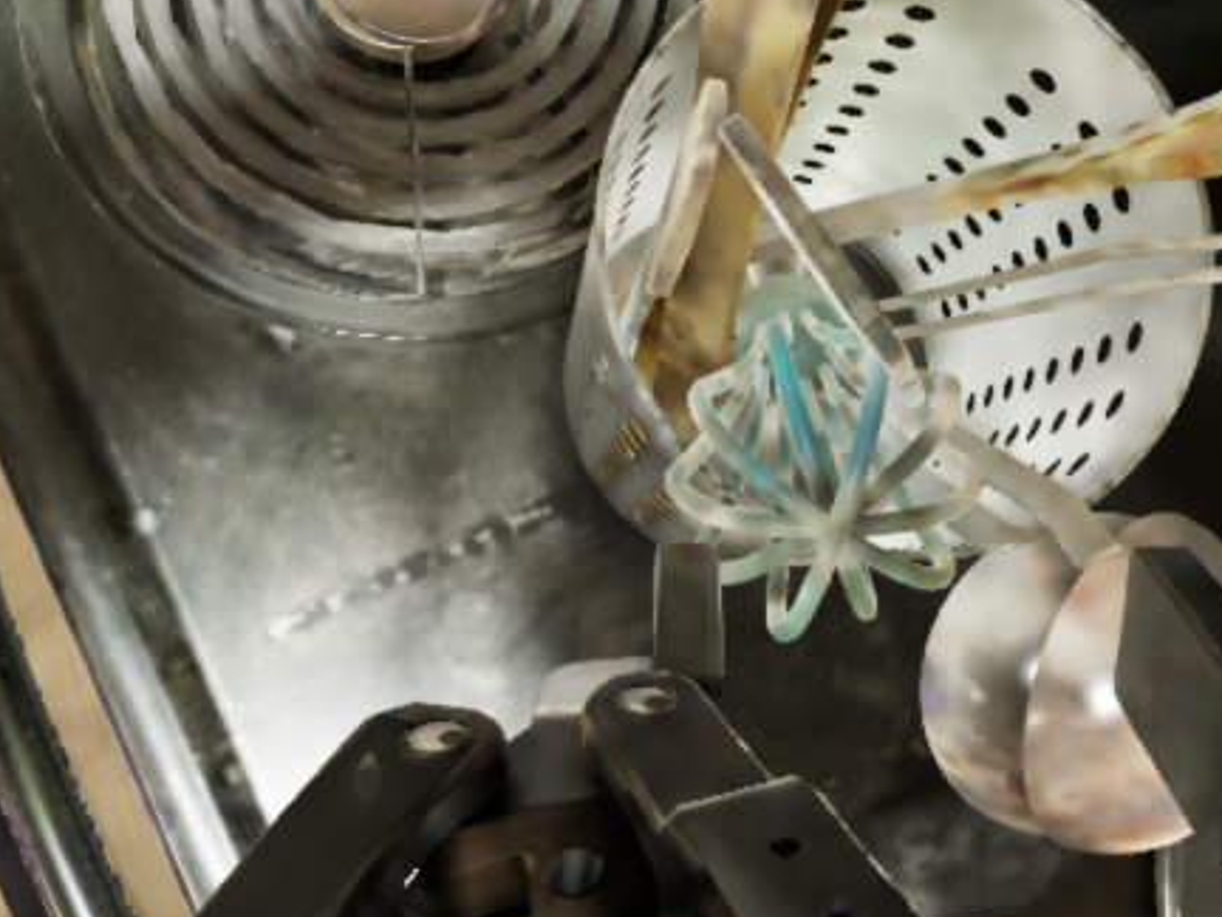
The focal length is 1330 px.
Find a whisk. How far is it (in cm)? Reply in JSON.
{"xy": [807, 358], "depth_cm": 29.7}
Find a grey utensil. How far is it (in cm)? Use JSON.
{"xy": [850, 298], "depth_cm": 17.8}
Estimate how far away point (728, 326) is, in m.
0.317
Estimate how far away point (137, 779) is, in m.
0.389
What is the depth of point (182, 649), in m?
0.399
